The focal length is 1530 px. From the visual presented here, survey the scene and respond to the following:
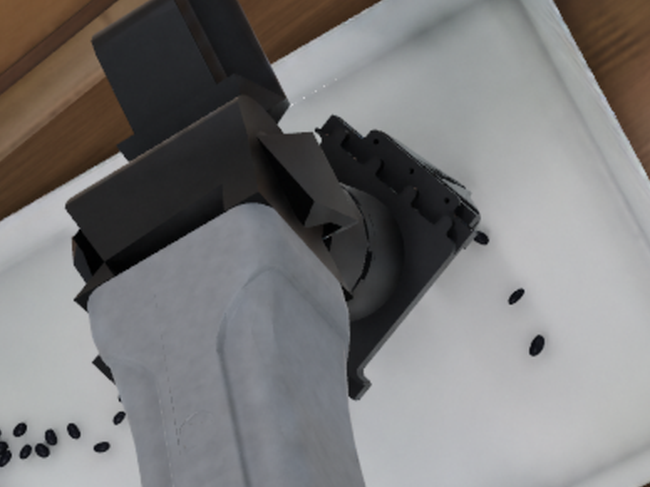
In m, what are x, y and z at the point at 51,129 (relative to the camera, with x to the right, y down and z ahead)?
(-0.143, -0.060, 0.802)

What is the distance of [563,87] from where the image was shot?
2.373 ft

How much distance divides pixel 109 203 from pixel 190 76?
0.241 feet

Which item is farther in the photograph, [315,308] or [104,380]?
[104,380]

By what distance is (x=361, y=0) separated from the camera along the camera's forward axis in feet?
2.488

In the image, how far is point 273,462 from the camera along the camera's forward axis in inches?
14.99

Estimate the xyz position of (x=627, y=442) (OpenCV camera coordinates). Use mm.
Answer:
(141, 93, 706)

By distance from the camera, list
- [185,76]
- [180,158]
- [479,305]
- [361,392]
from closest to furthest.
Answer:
[180,158], [185,76], [361,392], [479,305]

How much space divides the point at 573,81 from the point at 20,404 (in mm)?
328

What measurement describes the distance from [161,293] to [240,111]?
69mm

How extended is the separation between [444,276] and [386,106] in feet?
0.293

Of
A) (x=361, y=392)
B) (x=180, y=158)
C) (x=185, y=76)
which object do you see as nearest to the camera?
(x=180, y=158)

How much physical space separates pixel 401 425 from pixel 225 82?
0.866 feet

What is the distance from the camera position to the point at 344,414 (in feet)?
1.424

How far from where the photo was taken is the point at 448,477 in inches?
28.69

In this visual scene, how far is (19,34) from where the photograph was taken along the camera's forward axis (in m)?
0.685

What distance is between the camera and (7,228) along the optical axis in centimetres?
77.3

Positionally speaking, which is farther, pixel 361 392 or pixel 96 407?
pixel 96 407

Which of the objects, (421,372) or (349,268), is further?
(421,372)

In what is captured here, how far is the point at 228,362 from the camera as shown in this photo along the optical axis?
40.9 cm

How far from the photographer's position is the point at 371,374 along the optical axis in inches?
29.24

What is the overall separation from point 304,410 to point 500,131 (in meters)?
0.353

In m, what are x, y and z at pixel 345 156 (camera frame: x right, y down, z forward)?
(0.009, -0.037, 0.642)
